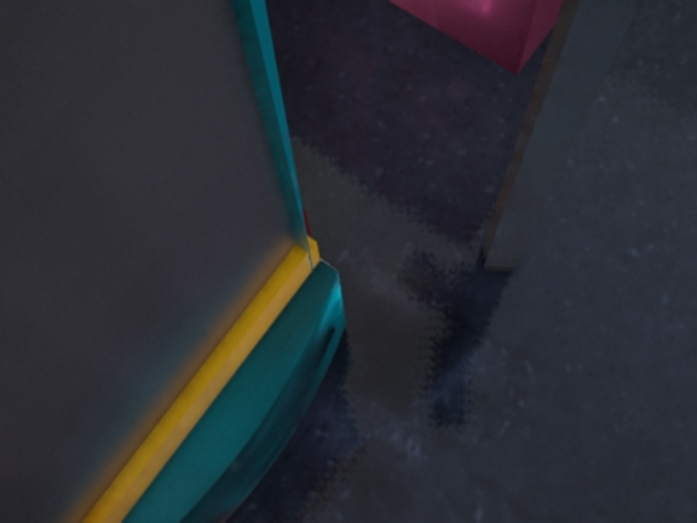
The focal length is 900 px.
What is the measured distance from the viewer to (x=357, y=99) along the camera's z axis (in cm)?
135.0

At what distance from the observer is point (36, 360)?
1.924 ft

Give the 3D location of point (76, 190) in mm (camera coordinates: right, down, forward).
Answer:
(-155, -40, 507)

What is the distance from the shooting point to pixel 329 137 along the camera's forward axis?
1333 mm

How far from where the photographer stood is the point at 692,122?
1320 millimetres

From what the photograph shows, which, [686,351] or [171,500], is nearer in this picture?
[171,500]

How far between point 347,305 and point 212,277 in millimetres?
481

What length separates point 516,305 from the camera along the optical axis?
124.3cm

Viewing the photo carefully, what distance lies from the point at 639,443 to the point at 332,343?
422 mm

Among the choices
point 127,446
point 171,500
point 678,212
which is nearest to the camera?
point 127,446

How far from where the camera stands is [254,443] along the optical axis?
986 millimetres

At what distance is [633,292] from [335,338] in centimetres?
41.8

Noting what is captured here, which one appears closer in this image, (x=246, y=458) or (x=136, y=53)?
(x=136, y=53)

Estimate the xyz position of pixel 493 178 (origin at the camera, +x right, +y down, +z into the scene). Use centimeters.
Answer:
(20.9, -12.0, 130.3)

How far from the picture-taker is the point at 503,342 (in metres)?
1.228

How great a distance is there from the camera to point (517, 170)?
94.4 centimetres

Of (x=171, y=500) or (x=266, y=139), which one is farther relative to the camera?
(x=171, y=500)

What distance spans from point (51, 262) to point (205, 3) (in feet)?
0.579

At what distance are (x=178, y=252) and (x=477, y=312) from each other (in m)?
0.639

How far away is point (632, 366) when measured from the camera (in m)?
1.212

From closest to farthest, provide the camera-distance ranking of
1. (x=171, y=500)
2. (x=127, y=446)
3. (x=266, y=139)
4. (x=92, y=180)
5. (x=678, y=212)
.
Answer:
(x=92, y=180) → (x=266, y=139) → (x=127, y=446) → (x=171, y=500) → (x=678, y=212)

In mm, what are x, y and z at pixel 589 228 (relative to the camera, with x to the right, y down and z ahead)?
(340, -47, 1275)

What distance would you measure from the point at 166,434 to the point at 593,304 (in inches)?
24.93
